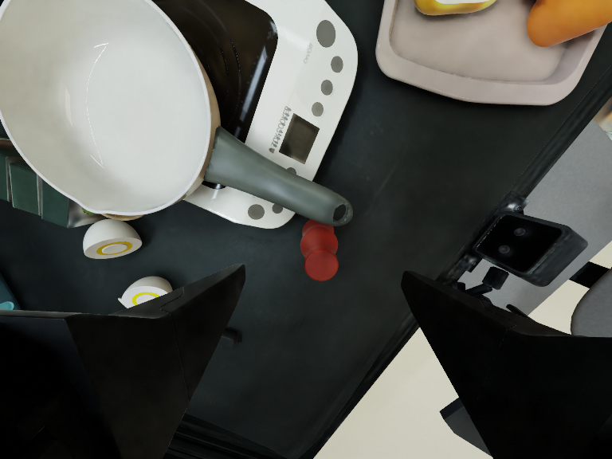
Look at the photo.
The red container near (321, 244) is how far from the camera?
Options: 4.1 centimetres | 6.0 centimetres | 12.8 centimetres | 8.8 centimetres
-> 12.8 centimetres
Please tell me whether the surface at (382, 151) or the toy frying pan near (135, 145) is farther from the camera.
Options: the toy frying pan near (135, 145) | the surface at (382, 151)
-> the surface at (382, 151)
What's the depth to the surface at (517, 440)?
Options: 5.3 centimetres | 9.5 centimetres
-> 5.3 centimetres
